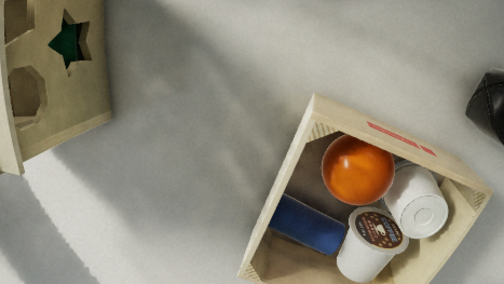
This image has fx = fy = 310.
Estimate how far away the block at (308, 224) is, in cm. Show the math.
Actual size: about 2.8 cm
Endpoints: (300, 242), (316, 210)
Size in pixels = sqrt((316 - 300)^2 + (242 - 210)^2) = 36 px
Depth = focal length * actual size / size in pixels = 310 * 2.8 / 36 = 24.1 cm
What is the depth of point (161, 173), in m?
0.262
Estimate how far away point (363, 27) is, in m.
0.208
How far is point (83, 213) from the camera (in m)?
0.292
